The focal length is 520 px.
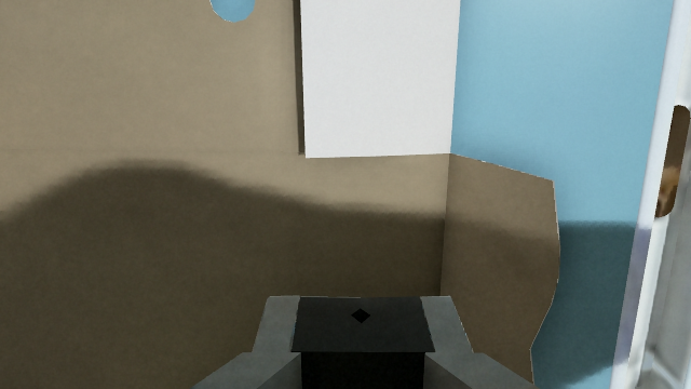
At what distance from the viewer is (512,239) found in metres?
0.111

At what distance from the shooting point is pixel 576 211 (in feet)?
0.409

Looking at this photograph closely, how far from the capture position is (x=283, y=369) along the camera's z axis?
0.063 meters

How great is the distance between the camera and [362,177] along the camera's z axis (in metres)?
0.122

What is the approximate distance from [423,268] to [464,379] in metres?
0.070

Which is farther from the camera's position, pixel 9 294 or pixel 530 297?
pixel 9 294

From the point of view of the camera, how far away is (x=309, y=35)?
4.11 inches

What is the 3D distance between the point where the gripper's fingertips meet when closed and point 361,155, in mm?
42

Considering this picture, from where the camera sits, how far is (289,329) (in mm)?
71

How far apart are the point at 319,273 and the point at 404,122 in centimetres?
4.5

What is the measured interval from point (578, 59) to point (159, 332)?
124 mm

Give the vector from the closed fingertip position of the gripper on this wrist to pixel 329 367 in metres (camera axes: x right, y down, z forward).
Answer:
(-0.004, 0.000, -0.020)

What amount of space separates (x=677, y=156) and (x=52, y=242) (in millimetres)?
390

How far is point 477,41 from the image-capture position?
113 mm

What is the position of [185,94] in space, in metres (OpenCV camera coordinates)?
(-0.036, -0.023, 0.118)

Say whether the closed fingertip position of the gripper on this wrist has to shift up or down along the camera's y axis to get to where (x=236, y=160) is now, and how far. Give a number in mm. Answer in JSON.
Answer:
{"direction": "up", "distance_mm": 31}

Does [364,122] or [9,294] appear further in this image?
[9,294]

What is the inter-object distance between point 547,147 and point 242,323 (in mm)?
89

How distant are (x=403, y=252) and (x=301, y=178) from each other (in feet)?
0.102

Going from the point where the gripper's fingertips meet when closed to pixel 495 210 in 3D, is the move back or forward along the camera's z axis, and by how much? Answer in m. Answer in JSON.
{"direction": "forward", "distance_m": 0.026}

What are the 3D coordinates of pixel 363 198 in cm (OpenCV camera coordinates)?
(0.4, 0.1, 12.4)

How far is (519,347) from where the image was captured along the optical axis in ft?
0.378

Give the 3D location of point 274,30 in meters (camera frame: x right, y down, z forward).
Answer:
(-0.015, -0.035, 0.112)

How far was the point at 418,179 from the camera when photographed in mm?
122
